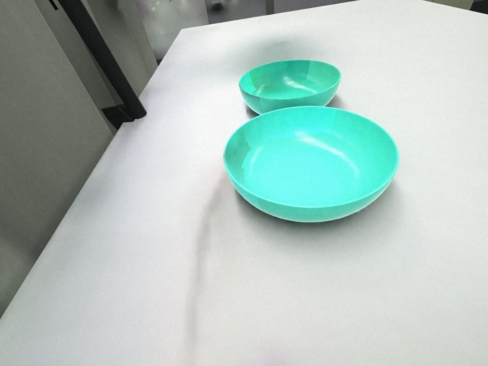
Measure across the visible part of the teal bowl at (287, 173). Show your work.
Physical span ~ 14.7 cm
Opposite edges: (223, 163), (398, 163)
Span in the image = 398 - 223 = 175 px
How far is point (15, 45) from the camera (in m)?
0.627
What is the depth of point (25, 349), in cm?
16.3
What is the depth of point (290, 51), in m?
0.552
